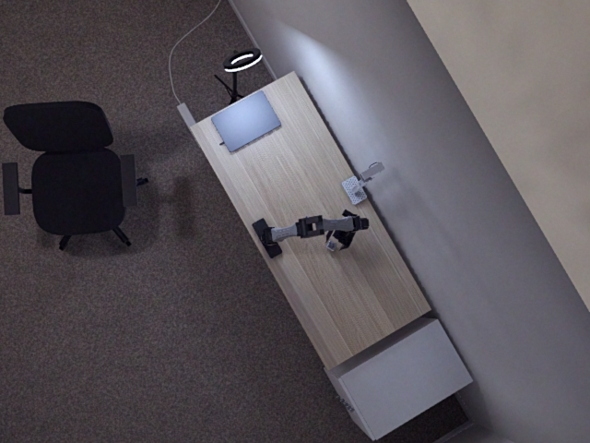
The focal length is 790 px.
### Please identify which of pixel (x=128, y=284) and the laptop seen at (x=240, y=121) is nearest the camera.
the laptop seen at (x=240, y=121)

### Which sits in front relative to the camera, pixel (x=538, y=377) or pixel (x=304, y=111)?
pixel (x=538, y=377)

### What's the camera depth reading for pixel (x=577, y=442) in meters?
approximately 3.02 m

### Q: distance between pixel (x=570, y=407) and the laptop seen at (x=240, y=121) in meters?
approximately 2.07 m

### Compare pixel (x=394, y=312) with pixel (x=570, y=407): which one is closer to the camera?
pixel (x=570, y=407)

